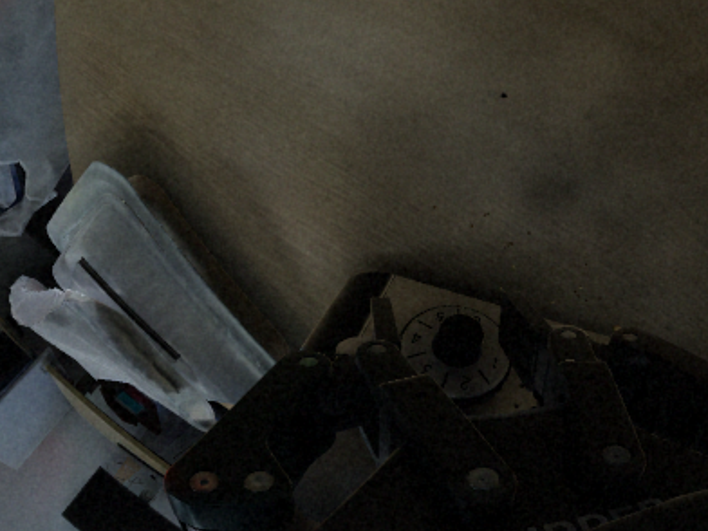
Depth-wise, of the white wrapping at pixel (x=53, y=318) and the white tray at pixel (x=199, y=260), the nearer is the white wrapping.
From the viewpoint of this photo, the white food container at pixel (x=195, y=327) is 0.293 m away.
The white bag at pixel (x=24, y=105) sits 0.377 m from the camera.
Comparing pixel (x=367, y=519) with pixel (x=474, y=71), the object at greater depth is pixel (x=474, y=71).
